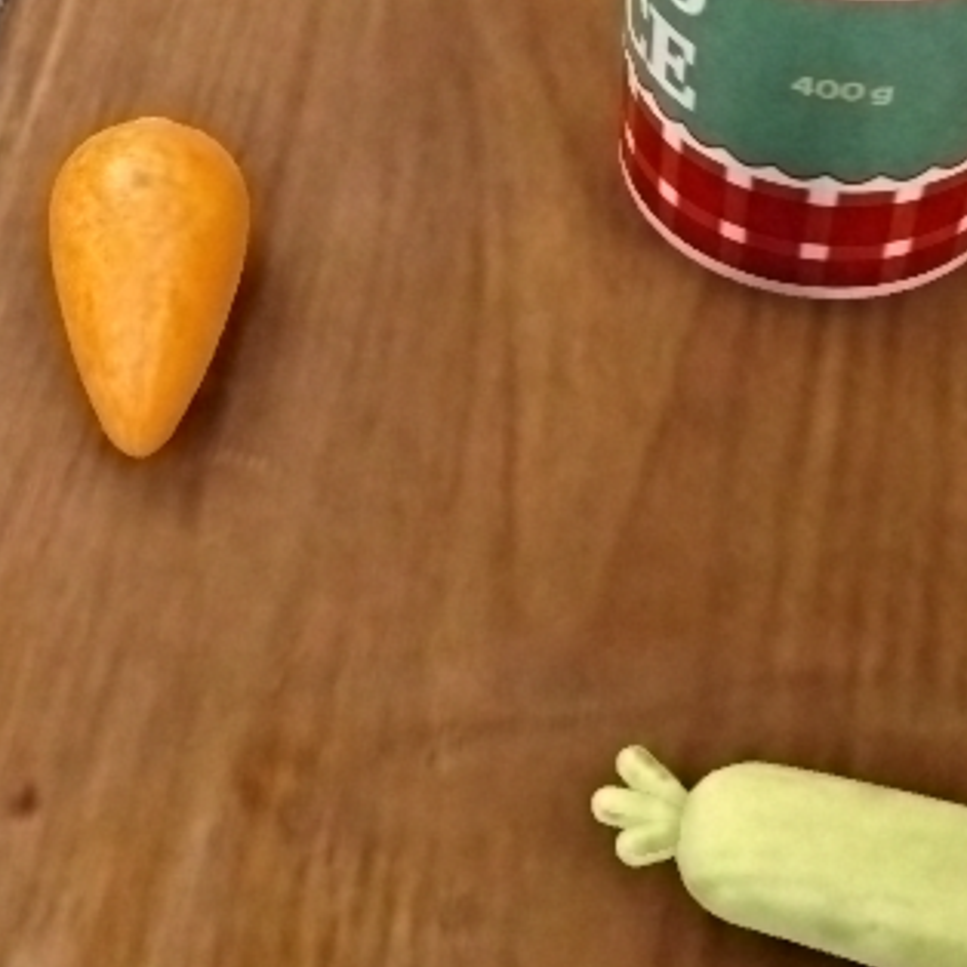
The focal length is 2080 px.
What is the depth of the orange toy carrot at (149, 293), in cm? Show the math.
True span ~ 5.4 cm
Endpoints: (149, 117), (149, 455)
Span in pixels = 455 - 117 = 338 px
Depth = focal length * true span / span in pixels = 2080 * 5.4 / 338 = 33.2 cm
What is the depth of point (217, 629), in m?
0.314
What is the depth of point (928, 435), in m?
0.319
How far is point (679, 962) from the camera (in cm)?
27.7
